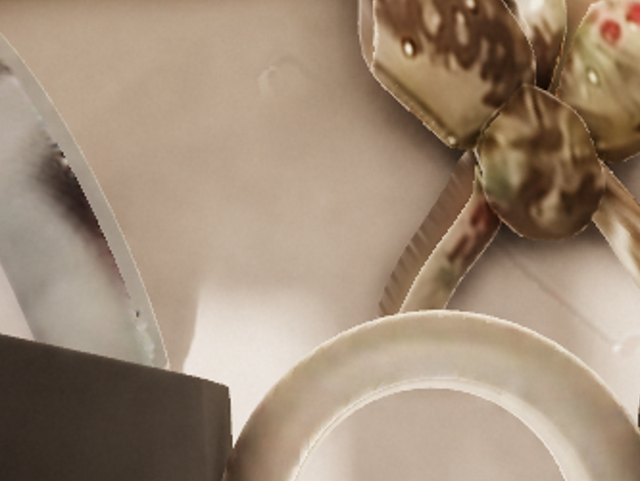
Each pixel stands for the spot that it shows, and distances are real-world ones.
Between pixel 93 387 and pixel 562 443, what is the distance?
0.169 ft

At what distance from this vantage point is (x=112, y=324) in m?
0.138

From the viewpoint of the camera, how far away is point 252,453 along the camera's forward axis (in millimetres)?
85

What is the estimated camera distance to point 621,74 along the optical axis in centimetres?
23.4

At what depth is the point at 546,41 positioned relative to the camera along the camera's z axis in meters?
0.236

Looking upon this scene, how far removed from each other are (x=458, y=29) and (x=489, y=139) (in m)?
0.027

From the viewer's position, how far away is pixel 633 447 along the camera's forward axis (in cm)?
8.4

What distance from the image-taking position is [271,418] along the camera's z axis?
85 mm

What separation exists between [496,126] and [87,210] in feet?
0.389

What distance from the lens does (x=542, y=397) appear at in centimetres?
8.5

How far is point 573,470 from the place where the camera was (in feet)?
0.290

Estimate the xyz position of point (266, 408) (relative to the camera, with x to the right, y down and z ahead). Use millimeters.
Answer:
(-5, 15, 86)

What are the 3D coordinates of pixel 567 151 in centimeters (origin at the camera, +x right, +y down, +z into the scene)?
(5.8, -2.1, 22.4)
